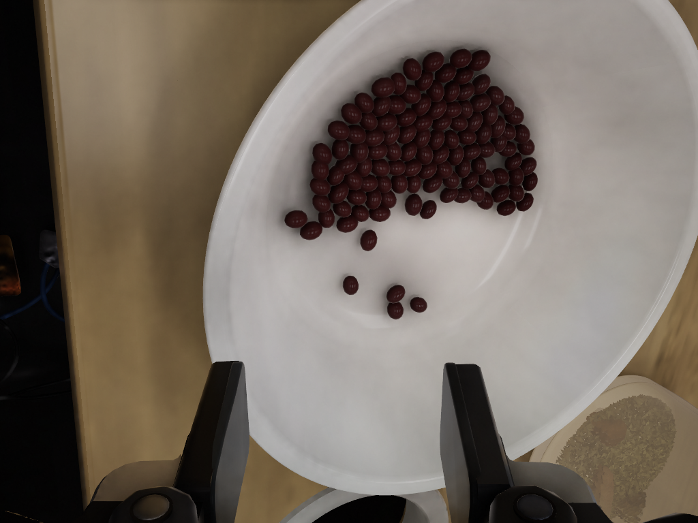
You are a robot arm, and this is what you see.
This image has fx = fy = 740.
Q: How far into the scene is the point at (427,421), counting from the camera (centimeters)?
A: 23.9 cm
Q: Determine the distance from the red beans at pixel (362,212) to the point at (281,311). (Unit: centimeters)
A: 3.8 cm
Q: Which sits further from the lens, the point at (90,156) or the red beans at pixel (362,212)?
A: The red beans at pixel (362,212)
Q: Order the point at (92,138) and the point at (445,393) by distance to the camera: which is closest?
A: The point at (445,393)
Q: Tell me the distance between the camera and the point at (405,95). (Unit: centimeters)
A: 21.1 cm
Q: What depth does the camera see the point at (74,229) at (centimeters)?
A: 19.7 cm
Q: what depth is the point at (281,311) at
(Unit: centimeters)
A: 22.0 cm
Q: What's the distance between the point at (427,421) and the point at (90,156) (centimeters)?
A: 13.1 cm
